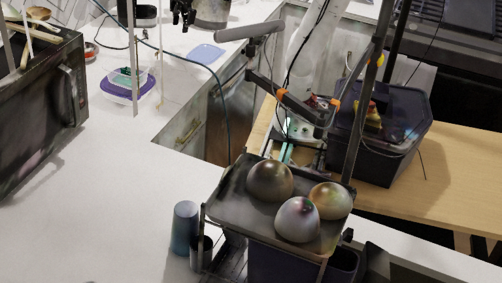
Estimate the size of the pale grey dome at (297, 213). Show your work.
True span ~ 9.2 cm
Opposite edges: (297, 196), (297, 242)
Span in pixels = 242 - 196 = 46 px
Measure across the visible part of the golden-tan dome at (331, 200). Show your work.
True span ~ 9.1 cm
Opposite edges: (319, 183), (342, 217)
Span in pixels = sqrt((342 - 319)**2 + (217 - 183)**2) = 41 px
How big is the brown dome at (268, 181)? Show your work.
True span ~ 10.7 cm
Opposite edges: (246, 181), (293, 181)
Span in pixels = 293 - 246 = 47 px
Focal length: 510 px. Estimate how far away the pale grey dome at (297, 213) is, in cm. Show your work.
Distance from the camera = focal length * true span / span in pixels = 510 * 9.2 / 46 = 102.0 cm
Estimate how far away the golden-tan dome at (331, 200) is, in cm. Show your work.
Distance from the camera = focal length * true span / span in pixels = 510 * 9.1 / 41 = 113.2 cm
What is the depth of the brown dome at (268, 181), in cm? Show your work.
Distance from the camera = focal length * true span / span in pixels = 510 * 10.7 / 47 = 116.1 cm
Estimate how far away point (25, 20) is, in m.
1.065
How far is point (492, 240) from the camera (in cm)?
266.8
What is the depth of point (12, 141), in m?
1.285
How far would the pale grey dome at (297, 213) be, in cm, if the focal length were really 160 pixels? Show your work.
Distance from the camera = focal length * true span / span in pixels = 160 * 9.2 / 46 = 32.0 cm
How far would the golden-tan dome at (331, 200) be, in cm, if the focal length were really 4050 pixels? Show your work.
Distance from the camera = focal length * true span / span in pixels = 4050 * 9.1 / 41 = 898.9 cm
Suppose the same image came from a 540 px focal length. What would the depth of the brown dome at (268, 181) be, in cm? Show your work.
Distance from the camera = focal length * true span / span in pixels = 540 * 10.7 / 47 = 122.9 cm
